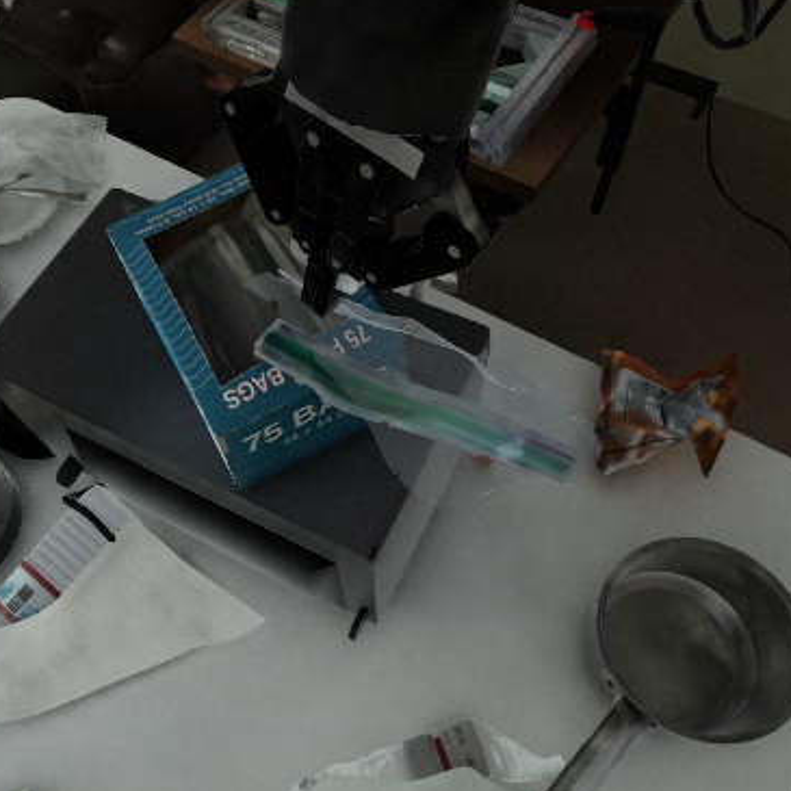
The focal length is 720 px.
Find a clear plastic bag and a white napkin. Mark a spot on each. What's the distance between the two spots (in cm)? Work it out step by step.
Clear plastic bag: at (419, 402), depth ≈ 34.9 cm
White napkin: at (118, 620), depth ≈ 64.9 cm
Gap across the image ≈ 29.0 cm
Depth gap = 64.9 − 34.9 = 30.0 cm
Distance = √(gap across the image² + depth gap²) = √(29.0² + 30.0²) = 41.7 cm
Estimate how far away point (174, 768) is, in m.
0.606
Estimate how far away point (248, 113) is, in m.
0.293
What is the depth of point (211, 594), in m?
0.667
